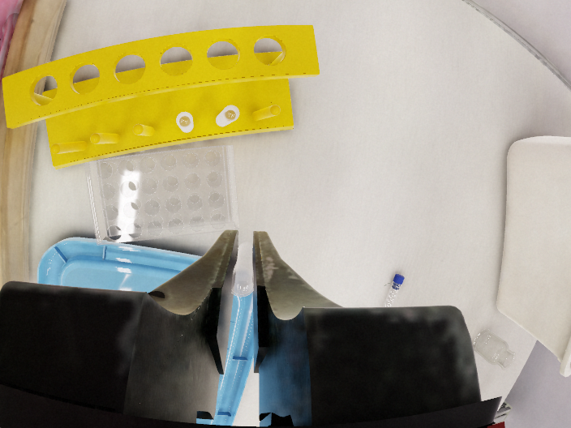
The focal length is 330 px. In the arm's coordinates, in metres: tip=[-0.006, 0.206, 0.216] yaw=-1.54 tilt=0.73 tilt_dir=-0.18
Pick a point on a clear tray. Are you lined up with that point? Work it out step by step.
Clear tray: at (101, 203)
Where the gripper would land if lowered straight down: (215, 181)
Error right in the image: about -0.102 m
Error up in the image: about -0.014 m
Image right, in the arm's axes = (cos(yaw), sin(yaw)) = (cos(-1.54), sin(-1.54)) = (0.031, -1.000)
Image up, in the arm's axes = (-sin(yaw), cos(yaw)) = (1.000, 0.031)
Move = error right * image right + error up * image up = -0.102 * (0.031, -1.000) + (-0.014) * (1.000, 0.031) = (-0.017, 0.102) m
Target = tip + move = (-0.006, 0.206) + (-0.017, 0.102) = (-0.023, 0.308) m
Distance to move = sqrt((-0.017)^2 + 0.102^2) = 0.103 m
Lined up (within 0.02 m)? 0.103 >= 0.02, so no
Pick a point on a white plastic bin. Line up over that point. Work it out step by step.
White plastic bin: at (552, 199)
Where the gripper would land if lowered straight down: (215, 181)
Error right in the image: about 0.405 m
Error up in the image: about 0.010 m, ignoring height (the point only appears below the landing spot because of the viewpoint)
Image right, in the arm's axes = (cos(yaw), sin(yaw)) = (cos(-1.54), sin(-1.54)) = (0.031, -1.000)
Image up, in the arm's axes = (-sin(yaw), cos(yaw)) = (1.000, 0.031)
Move = error right * image right + error up * image up = 0.405 * (0.031, -1.000) + 0.010 * (1.000, 0.031) = (0.023, -0.405) m
Target = tip + move = (-0.006, 0.206) + (0.023, -0.405) = (0.017, -0.199) m
Distance to move = sqrt(0.023^2 + (-0.405)^2) = 0.406 m
Lined up before moving (within 0.02 m)? 0.406 >= 0.02, so no
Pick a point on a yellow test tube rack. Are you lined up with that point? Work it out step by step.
Yellow test tube rack: at (200, 89)
Where the gripper would land if lowered straight down: (215, 181)
Error right in the image: about -0.015 m
Error up in the image: about 0.086 m
Image right, in the arm's axes = (cos(yaw), sin(yaw)) = (cos(-1.54), sin(-1.54)) = (0.031, -1.000)
Image up, in the arm's axes = (-sin(yaw), cos(yaw)) = (1.000, 0.031)
Move = error right * image right + error up * image up = -0.015 * (0.031, -1.000) + 0.086 * (1.000, 0.031) = (0.086, 0.018) m
Target = tip + move = (-0.006, 0.206) + (0.086, 0.018) = (0.080, 0.224) m
Distance to move = sqrt(0.086^2 + 0.018^2) = 0.088 m
Lined up (within 0.02 m)? 0.088 >= 0.02, so no
